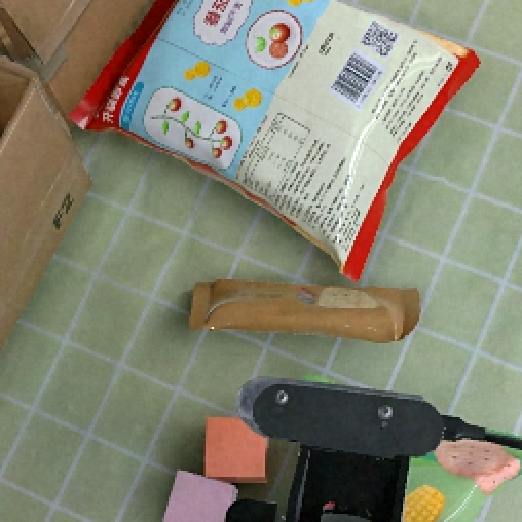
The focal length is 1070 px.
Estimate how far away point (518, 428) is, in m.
0.642
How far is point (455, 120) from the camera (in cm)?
69.6
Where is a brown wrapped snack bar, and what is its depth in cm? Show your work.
Position in the image: (358, 321)
Edges: (191, 305), (420, 316)
Size in the image = √((420 - 191)² + (316 - 305)²) = 229 px
True size ≈ 13.8 cm
Depth = focal length × true size / size in the image = 1070 × 13.8 / 229 = 64.5 cm
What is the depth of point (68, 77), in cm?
66.4
